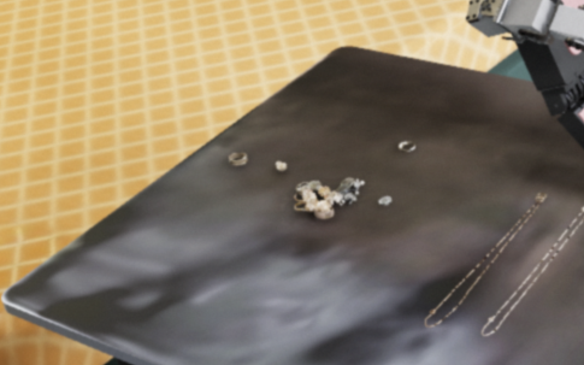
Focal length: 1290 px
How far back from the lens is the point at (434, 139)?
It's 1.50 m away.
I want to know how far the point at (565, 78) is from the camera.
Roughly 1.26 m.
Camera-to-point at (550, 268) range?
Estimated at 1.25 m.
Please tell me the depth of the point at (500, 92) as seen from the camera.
I'd say 1.56 m.
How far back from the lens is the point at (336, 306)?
I'd estimate 1.26 m.
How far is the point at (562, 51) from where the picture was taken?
The depth is 1.26 m.
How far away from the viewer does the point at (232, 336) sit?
I'd say 1.25 m.
